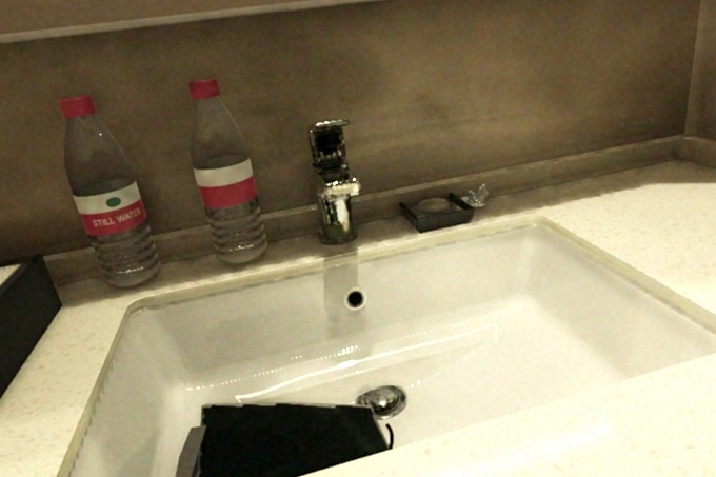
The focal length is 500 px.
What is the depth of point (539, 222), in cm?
64.1
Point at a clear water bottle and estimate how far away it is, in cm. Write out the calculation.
Position in the image: (97, 201)
Edge pixels: (80, 115), (137, 287)
Span in the image = sqrt((137 - 80)^2 + (287 - 115)^2) = 181 px
True span ≈ 19.3 cm
Depth = focal length * true span / span in the image = 500 * 19.3 / 181 = 53.3 cm
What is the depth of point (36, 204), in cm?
58.4
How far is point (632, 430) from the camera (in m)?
0.306
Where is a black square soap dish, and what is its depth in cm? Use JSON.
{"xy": [451, 218], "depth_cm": 62.4}
